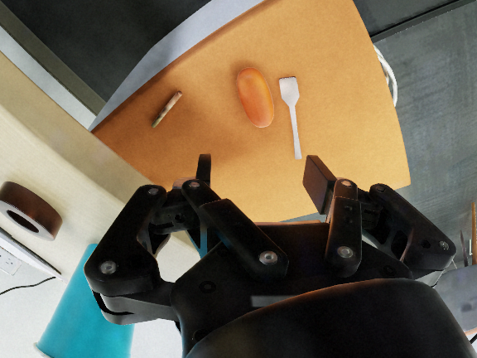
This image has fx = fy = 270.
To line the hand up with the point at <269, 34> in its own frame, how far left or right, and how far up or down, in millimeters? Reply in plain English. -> The in-plane displacement from the gripper axis to the point at <269, 34> amounts to 33 mm to the right and 89 mm up.
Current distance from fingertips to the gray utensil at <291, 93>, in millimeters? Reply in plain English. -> Measured from the fingertips, the gray utensil is 186 mm away.
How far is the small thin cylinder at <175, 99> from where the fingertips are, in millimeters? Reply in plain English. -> From the end effector fingertips to the small thin cylinder it is 221 mm.
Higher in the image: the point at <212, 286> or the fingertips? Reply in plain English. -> In the image, the fingertips appear higher than the point at <212, 286>.
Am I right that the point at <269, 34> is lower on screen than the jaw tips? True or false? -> False.
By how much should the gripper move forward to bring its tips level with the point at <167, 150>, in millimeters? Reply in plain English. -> Along the gripper's pointing direction, the point at <167, 150> lies ahead of the fingertips by 264 mm.
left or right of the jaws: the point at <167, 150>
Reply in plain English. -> For alignment with the point at <167, 150>, the direction of travel is left.
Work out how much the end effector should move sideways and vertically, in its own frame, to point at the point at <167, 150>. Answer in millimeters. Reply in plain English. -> The sideways and vertical offset from the gripper's axis to the point at <167, 150> is 110 mm to the left and 100 mm down.
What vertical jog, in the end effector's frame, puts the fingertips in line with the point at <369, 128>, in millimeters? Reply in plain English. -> The TCP, moving up or down in gripper coordinates to center on the point at <369, 128>, needs to go 26 mm down.
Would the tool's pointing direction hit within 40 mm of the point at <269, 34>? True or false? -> False.
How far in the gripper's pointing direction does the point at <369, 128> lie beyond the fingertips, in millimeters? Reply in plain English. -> The approach depth from the fingertips to the point at <369, 128> is about 169 mm.
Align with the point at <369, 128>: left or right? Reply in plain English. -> Horizontally, the point at <369, 128> is offset from the gripper to the right.
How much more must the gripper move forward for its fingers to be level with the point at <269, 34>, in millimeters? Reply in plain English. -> The forward distance from the fingertips along the gripper's pointing direction to the point at <269, 34> is 150 mm.
